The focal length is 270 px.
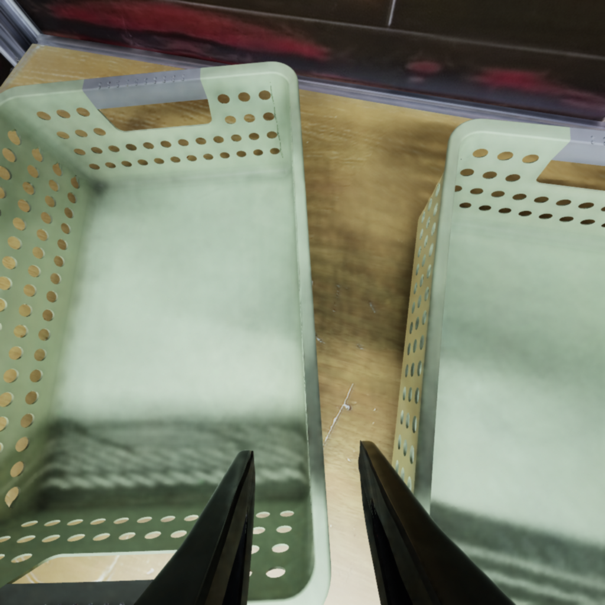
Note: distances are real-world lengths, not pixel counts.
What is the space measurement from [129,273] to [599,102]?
457 mm

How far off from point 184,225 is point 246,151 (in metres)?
0.09

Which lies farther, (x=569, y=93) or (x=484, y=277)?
(x=569, y=93)

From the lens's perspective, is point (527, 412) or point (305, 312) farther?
point (527, 412)

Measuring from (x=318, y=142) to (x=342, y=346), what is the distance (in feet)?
0.65

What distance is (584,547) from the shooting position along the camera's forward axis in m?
0.17

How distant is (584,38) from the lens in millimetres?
216

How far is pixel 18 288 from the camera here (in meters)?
0.19

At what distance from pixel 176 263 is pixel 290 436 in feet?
0.55

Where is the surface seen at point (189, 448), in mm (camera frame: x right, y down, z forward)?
(-81, 105, 196)

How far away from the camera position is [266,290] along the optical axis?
22.4cm

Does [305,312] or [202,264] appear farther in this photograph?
[202,264]

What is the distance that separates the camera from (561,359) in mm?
198

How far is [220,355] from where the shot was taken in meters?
0.21

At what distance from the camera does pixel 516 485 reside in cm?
17.9

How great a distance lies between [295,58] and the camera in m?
0.29

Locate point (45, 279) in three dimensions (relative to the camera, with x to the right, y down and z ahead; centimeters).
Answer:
(-19.4, -1.8, 20.5)

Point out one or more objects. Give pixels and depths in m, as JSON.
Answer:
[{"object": "green basket", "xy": [135, 383], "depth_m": 0.210}]
